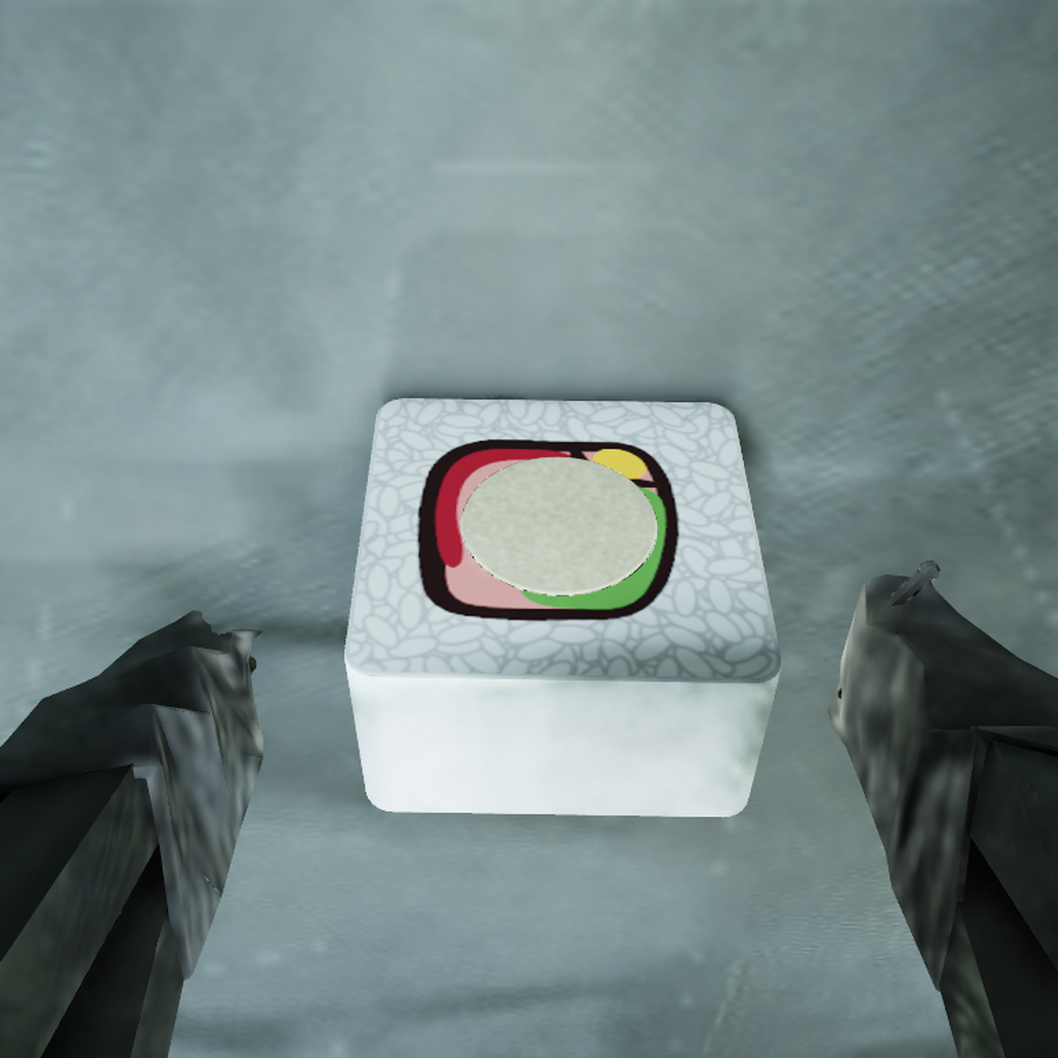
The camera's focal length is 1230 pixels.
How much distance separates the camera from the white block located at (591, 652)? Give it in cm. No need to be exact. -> Estimated at 10 centimeters.
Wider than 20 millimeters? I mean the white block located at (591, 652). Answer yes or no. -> yes
